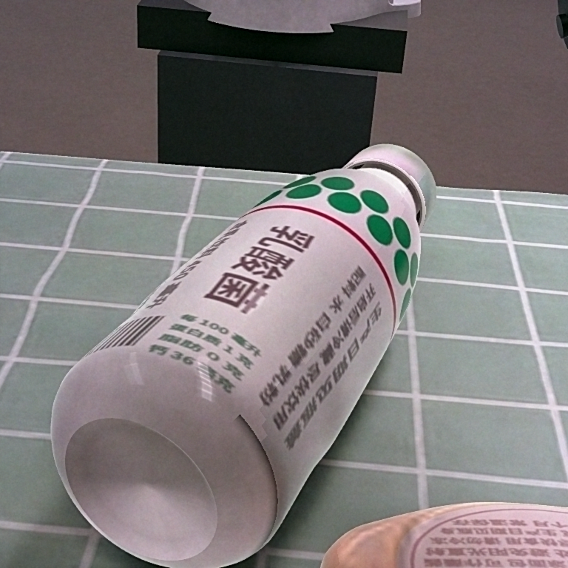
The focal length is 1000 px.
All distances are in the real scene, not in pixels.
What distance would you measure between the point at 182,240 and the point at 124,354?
0.606 ft

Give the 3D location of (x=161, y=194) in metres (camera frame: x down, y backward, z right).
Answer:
(-0.041, -0.464, -0.057)

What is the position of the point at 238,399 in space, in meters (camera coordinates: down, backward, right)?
(0.028, -0.243, -0.011)

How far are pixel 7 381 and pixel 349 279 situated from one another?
12.6 centimetres

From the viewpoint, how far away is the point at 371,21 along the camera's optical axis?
0.632m

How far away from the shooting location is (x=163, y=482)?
252 mm

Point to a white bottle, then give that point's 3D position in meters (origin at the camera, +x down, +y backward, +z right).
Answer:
(333, 263), at (-0.006, -0.299, 0.015)

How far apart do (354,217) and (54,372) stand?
4.62 inches

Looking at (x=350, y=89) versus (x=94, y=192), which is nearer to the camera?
(x=94, y=192)

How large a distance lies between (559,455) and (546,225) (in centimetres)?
16.1

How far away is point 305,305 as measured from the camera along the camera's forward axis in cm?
27.9

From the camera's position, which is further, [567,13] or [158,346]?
[158,346]

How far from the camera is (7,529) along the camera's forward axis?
28.4cm

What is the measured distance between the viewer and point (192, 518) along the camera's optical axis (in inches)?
9.99

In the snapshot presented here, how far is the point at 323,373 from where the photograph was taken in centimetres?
27.3

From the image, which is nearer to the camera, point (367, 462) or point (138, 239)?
point (367, 462)

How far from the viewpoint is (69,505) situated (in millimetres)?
294

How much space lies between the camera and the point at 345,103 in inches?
25.15
